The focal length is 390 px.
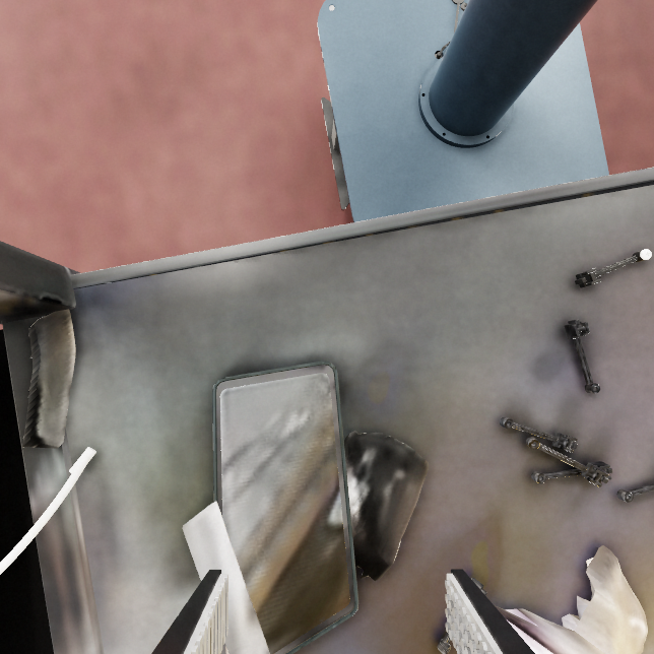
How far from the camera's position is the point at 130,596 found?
9.40 inches

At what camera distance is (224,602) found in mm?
137

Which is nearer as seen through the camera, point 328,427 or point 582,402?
point 328,427

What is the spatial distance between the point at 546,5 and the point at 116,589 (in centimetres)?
75.0

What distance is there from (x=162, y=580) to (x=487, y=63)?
2.513 feet

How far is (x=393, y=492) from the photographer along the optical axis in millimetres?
246

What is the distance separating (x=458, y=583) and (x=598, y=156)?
3.140 feet

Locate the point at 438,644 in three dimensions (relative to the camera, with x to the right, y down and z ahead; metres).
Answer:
(0.071, 0.203, 0.242)

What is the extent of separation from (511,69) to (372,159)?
0.873 feet

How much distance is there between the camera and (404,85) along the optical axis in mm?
819

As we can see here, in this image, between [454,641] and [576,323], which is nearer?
[454,641]

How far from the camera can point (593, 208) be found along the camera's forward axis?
278mm

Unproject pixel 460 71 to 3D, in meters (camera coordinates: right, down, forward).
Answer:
(0.219, -0.416, 0.679)

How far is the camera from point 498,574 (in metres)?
0.25

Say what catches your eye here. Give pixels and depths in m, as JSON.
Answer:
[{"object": "slender black rod", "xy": [585, 277], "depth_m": 0.267}, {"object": "clip", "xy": [590, 472], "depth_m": 0.249}, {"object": "phone", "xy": [263, 496], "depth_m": 0.236}, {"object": "thin flat strip", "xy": [241, 643], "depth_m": 0.226}]

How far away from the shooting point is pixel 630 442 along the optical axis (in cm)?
26.6

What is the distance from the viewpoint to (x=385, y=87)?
81.7cm

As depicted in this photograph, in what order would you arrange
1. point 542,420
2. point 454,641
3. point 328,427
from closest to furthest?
point 454,641 → point 328,427 → point 542,420
